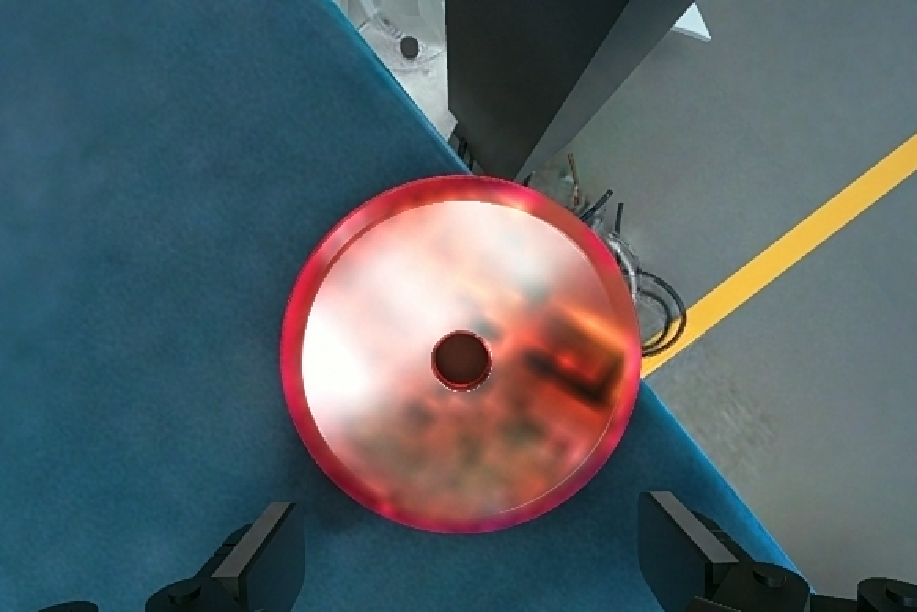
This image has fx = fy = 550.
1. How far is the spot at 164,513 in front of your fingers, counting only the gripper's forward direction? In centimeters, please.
1
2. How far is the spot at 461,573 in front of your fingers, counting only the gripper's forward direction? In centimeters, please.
1
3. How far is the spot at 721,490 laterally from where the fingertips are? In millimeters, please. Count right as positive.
+73
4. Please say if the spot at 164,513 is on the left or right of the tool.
left
